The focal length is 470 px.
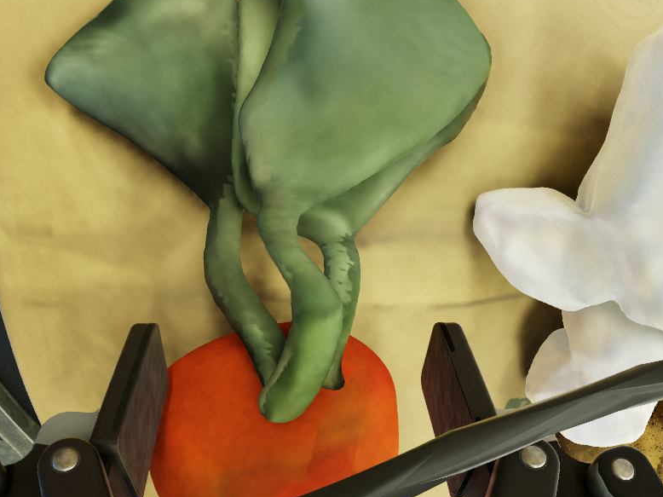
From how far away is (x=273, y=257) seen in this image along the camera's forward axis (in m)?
0.097

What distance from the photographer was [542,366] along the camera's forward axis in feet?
0.539

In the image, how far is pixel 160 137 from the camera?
11.9 centimetres

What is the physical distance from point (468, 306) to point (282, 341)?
0.087 m

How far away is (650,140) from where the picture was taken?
0.091 meters

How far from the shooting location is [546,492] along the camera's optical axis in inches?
2.57

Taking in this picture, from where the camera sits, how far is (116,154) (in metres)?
0.134

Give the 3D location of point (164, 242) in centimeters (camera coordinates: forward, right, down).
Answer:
(14.8, -5.6, -0.2)

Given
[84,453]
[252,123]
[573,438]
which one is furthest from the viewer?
[573,438]

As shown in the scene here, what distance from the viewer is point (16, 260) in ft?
0.474

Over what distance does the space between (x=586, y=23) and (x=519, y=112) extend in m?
0.042

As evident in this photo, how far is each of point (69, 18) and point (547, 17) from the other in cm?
15.0

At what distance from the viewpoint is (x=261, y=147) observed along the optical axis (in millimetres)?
95

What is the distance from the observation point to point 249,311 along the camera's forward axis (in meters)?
0.106

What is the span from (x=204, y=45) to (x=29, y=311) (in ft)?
0.401

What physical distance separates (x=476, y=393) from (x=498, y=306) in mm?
90

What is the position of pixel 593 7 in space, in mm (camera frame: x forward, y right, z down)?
(128, 91, -81)

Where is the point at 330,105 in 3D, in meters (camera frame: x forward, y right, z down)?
(0.094, 0.000, -0.030)

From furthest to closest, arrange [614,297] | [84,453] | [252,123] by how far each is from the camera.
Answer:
[614,297] > [252,123] > [84,453]

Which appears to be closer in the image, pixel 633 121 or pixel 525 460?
pixel 525 460

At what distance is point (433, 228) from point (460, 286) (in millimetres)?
26

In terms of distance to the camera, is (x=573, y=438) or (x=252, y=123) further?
(x=573, y=438)
